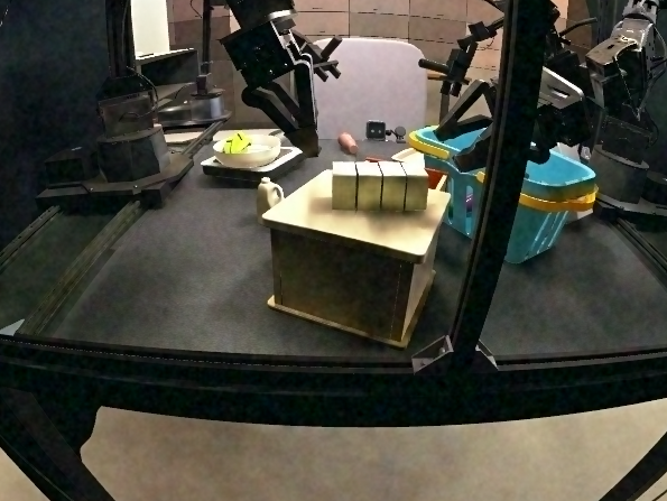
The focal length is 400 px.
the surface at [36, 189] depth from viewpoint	655 millimetres
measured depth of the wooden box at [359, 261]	343 millimetres
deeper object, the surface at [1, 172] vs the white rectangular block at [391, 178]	the surface at [1, 172]
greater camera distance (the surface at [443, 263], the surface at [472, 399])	the surface at [443, 263]
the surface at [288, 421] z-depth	387 millimetres
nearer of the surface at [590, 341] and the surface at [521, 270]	the surface at [590, 341]
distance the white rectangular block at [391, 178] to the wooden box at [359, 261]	81 millimetres
